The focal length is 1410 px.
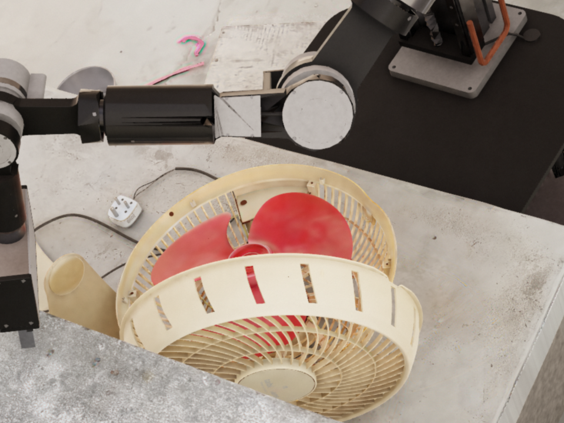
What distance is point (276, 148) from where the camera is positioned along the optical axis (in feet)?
7.432

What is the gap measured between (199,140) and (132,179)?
89.0cm

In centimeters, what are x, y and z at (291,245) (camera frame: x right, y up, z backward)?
(1.4, -4.7, -194.6)

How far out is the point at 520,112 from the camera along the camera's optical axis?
2.243 metres

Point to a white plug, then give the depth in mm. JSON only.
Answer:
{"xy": [118, 213], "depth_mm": 2256}

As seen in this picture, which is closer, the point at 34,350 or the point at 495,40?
the point at 34,350

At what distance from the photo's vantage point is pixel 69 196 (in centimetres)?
234.4

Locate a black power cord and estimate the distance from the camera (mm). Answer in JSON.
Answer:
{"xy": [104, 225], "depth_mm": 2268}

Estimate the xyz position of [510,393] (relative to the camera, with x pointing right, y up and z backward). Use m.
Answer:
(0.304, -0.243, -1.878)

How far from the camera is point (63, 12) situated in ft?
10.643

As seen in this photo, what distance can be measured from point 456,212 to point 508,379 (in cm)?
29.7

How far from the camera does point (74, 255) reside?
1913 mm

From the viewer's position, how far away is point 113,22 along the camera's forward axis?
3170 mm

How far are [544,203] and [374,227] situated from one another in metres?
0.389

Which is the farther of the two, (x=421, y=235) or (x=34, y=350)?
(x=421, y=235)

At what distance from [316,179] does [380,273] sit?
1.229 feet

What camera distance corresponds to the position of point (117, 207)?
7.428 feet

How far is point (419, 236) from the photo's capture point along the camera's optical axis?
6.807ft
